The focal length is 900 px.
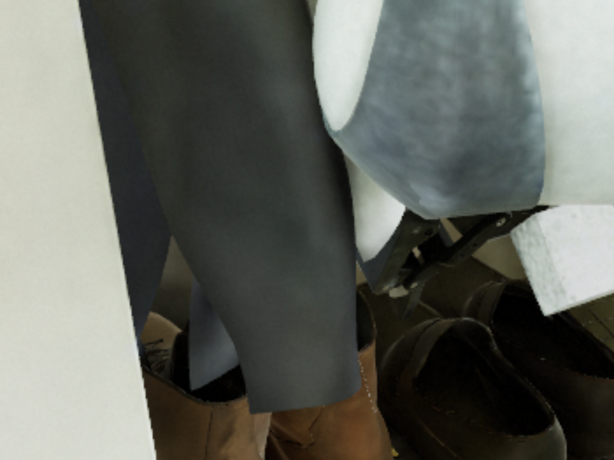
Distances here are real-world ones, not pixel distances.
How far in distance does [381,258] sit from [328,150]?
0.500ft

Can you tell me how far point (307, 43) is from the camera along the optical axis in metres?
0.284

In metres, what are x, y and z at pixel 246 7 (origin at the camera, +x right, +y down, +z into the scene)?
(-0.018, -0.066, 0.274)

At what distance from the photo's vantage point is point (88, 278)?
0.294 meters

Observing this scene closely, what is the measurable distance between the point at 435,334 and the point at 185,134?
1.404 ft

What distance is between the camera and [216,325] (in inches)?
17.26

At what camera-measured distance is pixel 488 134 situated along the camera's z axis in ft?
0.701

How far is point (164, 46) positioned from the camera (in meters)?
0.284

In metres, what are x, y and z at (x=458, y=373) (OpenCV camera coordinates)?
(0.128, 0.121, 0.752)

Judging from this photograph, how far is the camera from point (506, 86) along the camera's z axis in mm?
208

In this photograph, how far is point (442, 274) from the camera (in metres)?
0.843

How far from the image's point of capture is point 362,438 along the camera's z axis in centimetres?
58.9

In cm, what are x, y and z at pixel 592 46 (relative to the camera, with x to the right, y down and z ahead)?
(6.7, -4.3, 20.9)

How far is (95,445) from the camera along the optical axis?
32.7 centimetres

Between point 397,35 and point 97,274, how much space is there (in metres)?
0.135
